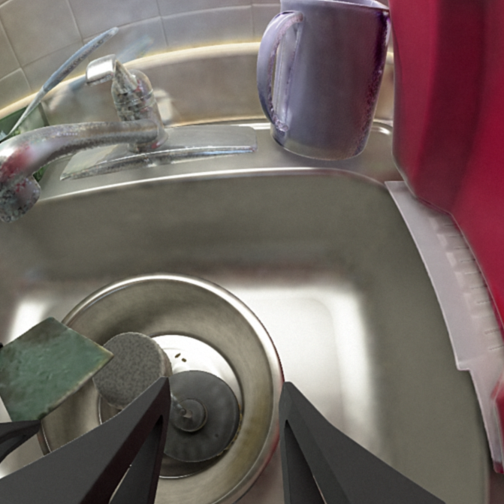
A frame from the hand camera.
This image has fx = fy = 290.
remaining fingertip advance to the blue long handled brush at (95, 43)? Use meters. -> 0.219m
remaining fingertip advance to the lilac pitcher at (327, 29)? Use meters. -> 0.135m
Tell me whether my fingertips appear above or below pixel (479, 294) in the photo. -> below
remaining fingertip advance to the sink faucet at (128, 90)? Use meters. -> 0.195m
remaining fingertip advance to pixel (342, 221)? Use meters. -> 0.232m
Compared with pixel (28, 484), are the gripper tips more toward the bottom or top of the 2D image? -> top
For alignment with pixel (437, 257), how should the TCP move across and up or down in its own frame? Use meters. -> right 0.161m, then up 0.026m
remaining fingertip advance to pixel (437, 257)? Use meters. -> 0.098m
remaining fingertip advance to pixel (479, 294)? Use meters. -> 0.065m
